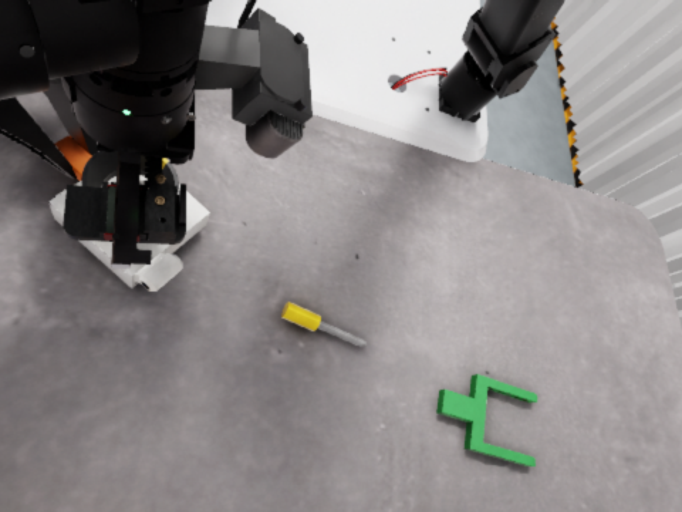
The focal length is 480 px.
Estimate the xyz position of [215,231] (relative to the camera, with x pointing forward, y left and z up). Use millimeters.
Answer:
(431, 111, 22)

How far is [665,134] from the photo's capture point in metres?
1.50

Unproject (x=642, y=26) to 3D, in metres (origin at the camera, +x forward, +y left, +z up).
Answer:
(1.665, -1.081, 0.820)

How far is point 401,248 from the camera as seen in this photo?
0.50 metres

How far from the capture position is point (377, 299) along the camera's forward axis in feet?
1.53

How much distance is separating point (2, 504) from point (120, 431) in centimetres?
7.5

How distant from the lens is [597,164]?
173.1cm

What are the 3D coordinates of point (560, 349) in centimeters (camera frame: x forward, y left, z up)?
(52.9, -24.8, -10.5)

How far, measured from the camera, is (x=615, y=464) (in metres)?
0.50

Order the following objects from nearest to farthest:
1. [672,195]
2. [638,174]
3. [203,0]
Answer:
[203,0]
[672,195]
[638,174]

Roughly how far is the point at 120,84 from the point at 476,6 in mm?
613

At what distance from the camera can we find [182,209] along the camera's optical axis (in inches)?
11.07

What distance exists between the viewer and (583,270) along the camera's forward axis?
1.922 feet

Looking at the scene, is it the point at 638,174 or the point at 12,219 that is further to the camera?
the point at 638,174

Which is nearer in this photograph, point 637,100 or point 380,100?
point 380,100

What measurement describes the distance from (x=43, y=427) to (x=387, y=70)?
485 mm

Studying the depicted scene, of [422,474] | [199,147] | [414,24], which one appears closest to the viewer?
[422,474]

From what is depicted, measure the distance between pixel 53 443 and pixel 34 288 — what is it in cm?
11.2

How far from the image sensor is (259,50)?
0.26 meters

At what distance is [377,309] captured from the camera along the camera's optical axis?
46.2 centimetres

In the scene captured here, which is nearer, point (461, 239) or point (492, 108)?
point (461, 239)

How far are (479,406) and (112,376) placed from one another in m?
0.32

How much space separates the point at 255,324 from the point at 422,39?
1.410 ft
